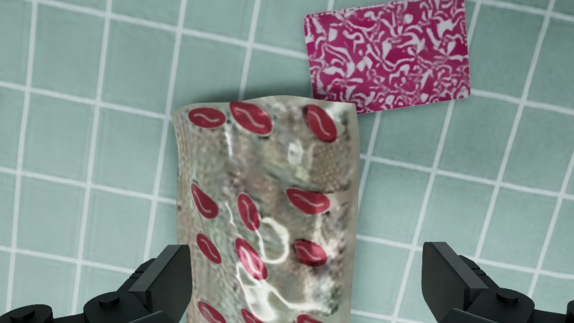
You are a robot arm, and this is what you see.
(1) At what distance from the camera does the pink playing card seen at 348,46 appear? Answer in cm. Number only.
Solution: 21.3
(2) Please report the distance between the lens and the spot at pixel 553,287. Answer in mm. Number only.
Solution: 237
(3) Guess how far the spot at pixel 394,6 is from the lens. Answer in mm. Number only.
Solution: 209
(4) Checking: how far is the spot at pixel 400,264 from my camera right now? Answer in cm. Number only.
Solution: 23.7
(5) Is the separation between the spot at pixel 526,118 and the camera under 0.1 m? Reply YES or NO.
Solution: NO.
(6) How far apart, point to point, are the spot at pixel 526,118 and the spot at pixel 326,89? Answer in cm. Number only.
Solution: 11.4
